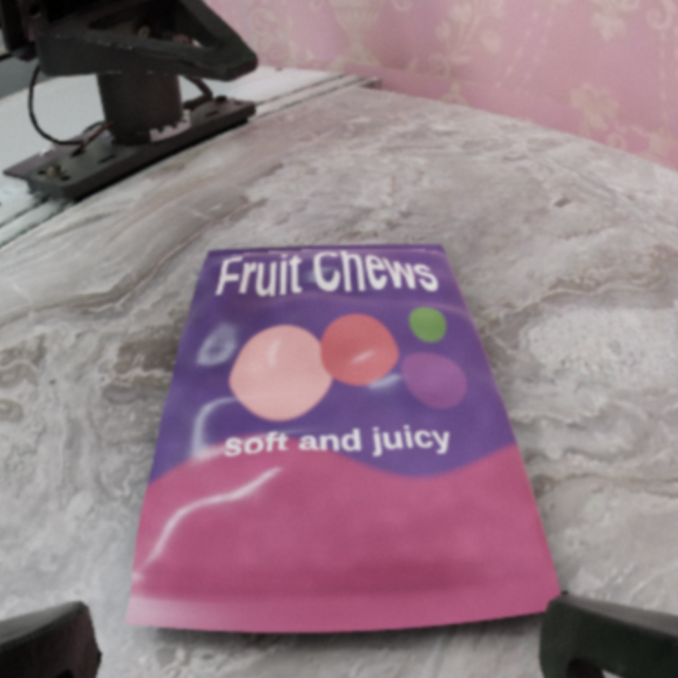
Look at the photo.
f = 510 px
What's the camera's distance to pixel (x=351, y=525)? [centimeters] A rough figure will do.
11 centimeters, roughly.
Find the distance between pixel (x=393, y=577) and the camera. [centimeters] A rough figure will do.
The camera is 11 centimeters from pixel (x=393, y=577).
Estimate the distance between the camera and pixel (x=323, y=670). [centimeters] A rough figure will do.
Close to 10 centimeters.
How far apart are pixel (x=368, y=309) and pixel (x=161, y=237) in real space, point to point? [centimeters] A rough figure will do.
Close to 14 centimeters.
